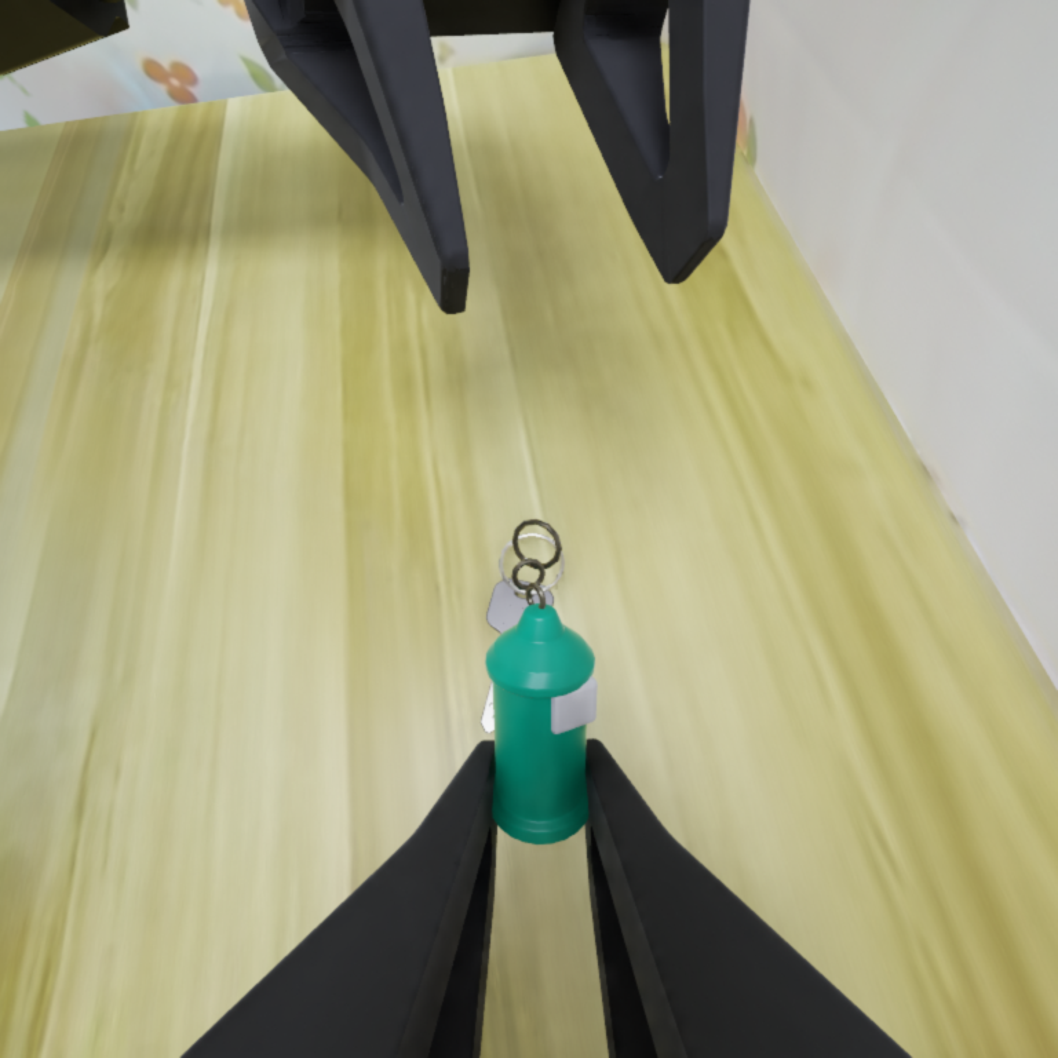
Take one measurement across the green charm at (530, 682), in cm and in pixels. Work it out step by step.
Physical size ~ 1.6 cm
Endpoints: (491, 684), (595, 679)
Apparent size = sqrt((595 - 491)**2 + (684 - 679)**2) = 104 px
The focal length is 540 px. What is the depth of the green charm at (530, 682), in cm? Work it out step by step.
Depth = focal length * physical size / apparent size = 540 * 1.6 / 104 = 8.3 cm
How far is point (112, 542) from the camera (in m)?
0.248
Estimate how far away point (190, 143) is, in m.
0.381
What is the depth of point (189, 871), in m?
0.190
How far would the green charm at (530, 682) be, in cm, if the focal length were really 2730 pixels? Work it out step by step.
Depth = focal length * physical size / apparent size = 2730 * 1.6 / 104 = 42.0 cm
